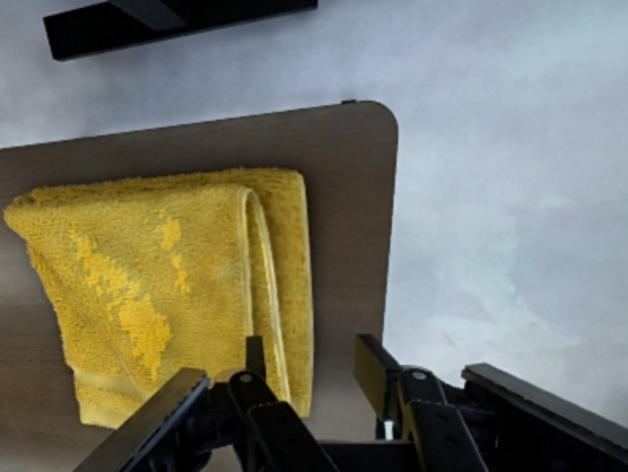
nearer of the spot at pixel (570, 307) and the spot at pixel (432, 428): spot at pixel (432, 428)
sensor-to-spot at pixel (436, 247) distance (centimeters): 93.7
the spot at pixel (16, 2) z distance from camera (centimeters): 80.5
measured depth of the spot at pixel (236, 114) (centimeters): 86.6
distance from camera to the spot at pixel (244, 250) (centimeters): 18.4
